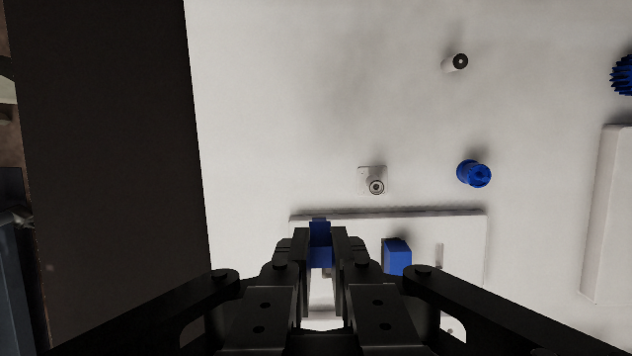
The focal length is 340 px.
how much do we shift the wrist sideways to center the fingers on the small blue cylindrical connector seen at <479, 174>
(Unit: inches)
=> Should be 3.4 inches to the right.
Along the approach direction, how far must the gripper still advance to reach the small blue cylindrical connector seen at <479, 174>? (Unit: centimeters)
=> Something like 4.4 centimeters.
